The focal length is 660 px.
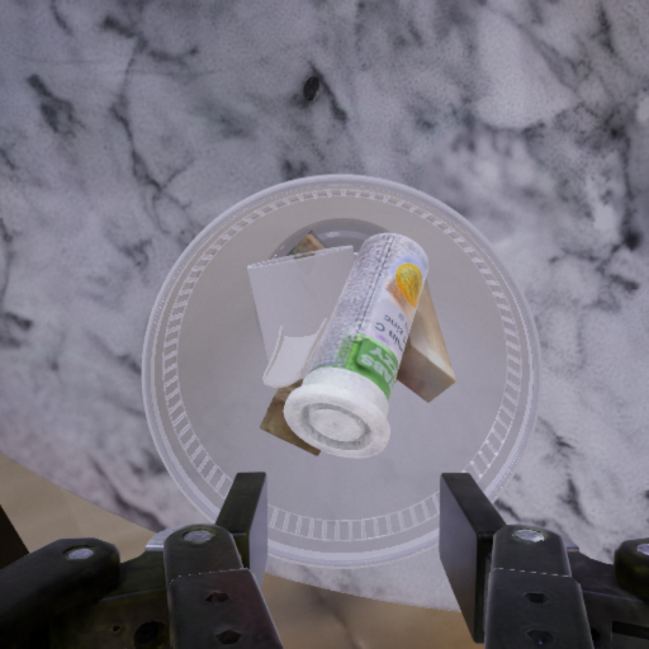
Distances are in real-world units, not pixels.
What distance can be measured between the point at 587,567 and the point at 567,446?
0.771ft

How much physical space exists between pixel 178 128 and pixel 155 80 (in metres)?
0.024

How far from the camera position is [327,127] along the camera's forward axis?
309mm

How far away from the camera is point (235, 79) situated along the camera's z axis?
306 millimetres

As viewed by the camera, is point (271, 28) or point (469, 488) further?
point (271, 28)

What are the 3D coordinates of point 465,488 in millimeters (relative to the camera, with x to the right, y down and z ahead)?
(31, 36, 144)

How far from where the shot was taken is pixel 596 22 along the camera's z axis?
0.971ft

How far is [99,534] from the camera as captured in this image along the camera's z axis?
1.171 metres

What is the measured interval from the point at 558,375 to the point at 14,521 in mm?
1124

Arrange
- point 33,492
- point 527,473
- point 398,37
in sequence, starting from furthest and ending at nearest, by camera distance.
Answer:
point 33,492, point 527,473, point 398,37

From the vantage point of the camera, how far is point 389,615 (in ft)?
3.876

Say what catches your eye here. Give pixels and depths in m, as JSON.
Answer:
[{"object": "pill bottle", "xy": [365, 318], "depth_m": 0.223}]

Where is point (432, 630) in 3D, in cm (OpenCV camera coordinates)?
(19.4, 54.9, 118.4)

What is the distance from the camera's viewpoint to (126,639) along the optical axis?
0.104 metres

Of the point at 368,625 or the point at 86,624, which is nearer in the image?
the point at 86,624

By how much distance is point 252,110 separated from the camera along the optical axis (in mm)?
308

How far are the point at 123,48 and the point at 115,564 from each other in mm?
266

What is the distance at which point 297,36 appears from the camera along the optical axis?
302 mm
